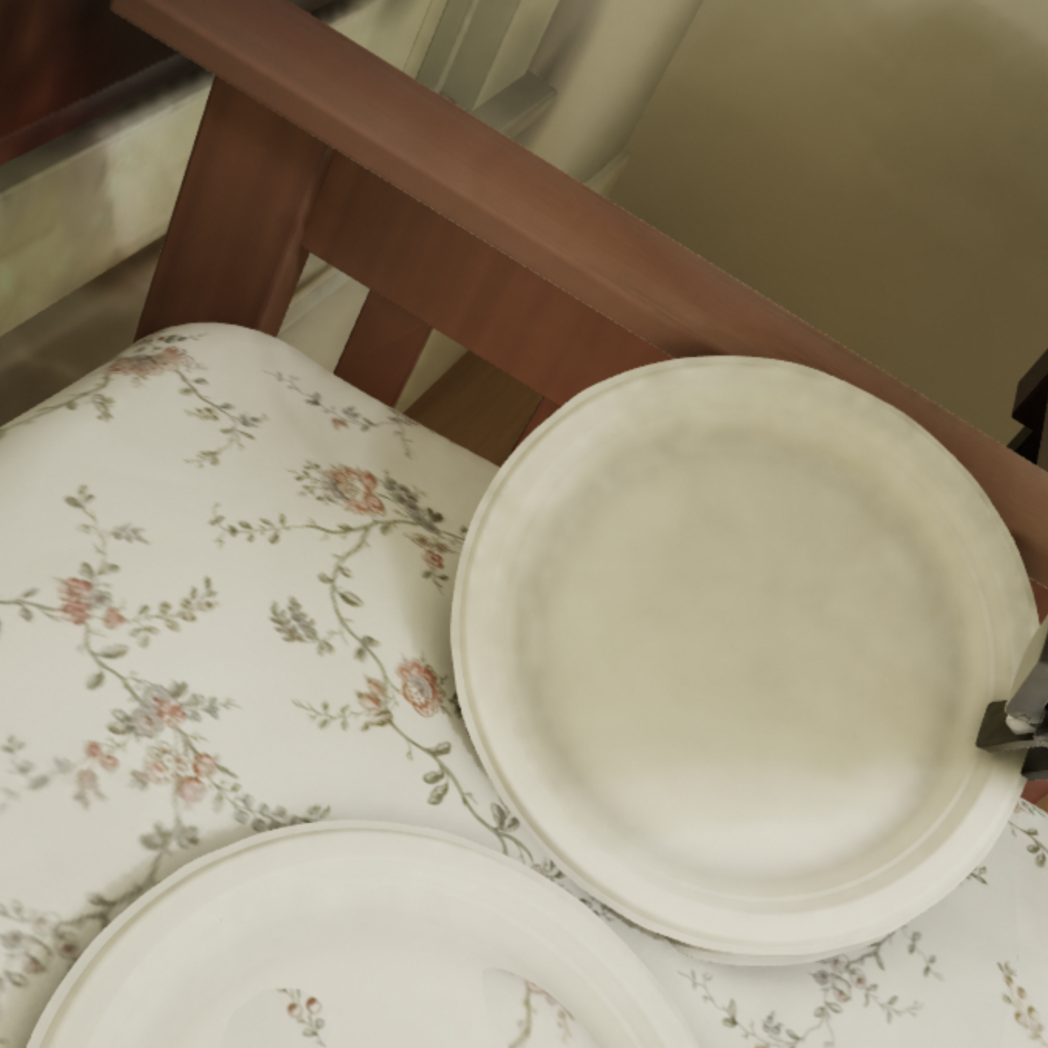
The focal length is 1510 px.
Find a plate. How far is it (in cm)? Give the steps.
Location: (800, 592)
Endpoints: (718, 950), (766, 358)
Apparent size = √((766 − 718)² + (950 − 358)²) = 594 px
True size ≈ 25.1 cm
Distance from the camera = focal length × true size / apparent size = 1510 × 25.1 / 594 = 63.8 cm
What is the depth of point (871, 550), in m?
0.663
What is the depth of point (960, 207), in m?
2.144
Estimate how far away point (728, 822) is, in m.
0.621
